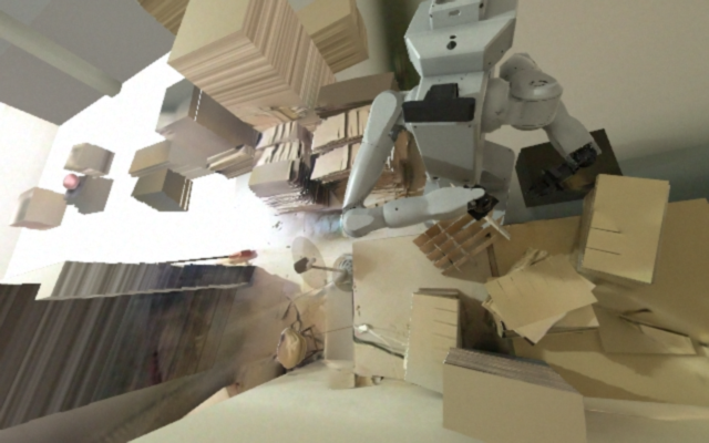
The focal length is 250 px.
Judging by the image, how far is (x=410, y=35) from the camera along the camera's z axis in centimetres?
70.3

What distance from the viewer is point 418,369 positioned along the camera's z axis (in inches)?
44.32

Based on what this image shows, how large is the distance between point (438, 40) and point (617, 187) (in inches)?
37.44

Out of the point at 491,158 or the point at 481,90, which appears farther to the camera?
the point at 491,158

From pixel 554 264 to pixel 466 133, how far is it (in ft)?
2.334

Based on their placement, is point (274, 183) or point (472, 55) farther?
point (274, 183)

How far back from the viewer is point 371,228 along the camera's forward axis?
36.00 inches

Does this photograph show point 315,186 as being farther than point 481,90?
Yes

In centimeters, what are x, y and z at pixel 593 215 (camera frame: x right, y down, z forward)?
(95.9, -2.4, 100.1)

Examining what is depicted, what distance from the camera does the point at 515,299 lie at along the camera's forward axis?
1026 millimetres

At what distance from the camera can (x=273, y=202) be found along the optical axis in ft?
7.632

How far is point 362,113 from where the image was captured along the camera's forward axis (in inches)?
66.85

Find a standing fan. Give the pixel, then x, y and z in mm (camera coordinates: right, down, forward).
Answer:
(301,250), at (-314, 175, 1486)

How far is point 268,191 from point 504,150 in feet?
5.713

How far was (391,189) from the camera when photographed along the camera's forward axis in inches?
79.79

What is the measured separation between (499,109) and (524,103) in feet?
0.198

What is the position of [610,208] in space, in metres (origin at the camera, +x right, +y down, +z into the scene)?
(1.011, -0.050, 0.983)

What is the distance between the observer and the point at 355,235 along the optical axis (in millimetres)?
941
